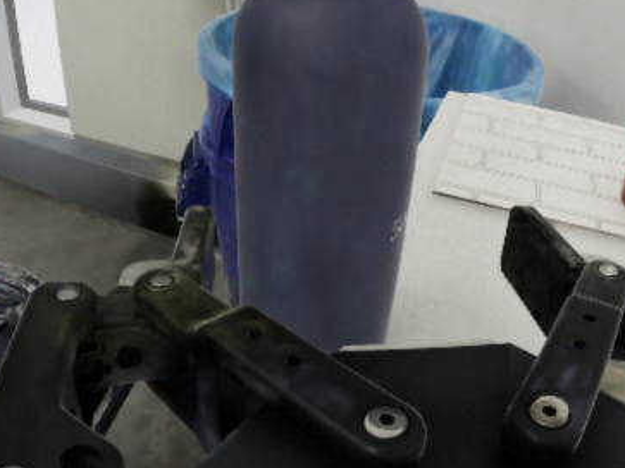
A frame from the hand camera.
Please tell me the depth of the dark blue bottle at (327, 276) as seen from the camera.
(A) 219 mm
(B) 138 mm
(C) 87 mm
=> (A)
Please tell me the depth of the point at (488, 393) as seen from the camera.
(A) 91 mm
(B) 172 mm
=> (A)
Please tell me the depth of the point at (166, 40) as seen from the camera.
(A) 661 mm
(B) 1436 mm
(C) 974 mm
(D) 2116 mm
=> (B)
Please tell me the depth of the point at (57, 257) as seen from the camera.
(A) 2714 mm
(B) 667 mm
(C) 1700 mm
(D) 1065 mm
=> (C)
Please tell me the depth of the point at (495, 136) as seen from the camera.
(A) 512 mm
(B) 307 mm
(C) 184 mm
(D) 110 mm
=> (A)
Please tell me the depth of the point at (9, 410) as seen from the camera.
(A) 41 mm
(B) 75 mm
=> (B)
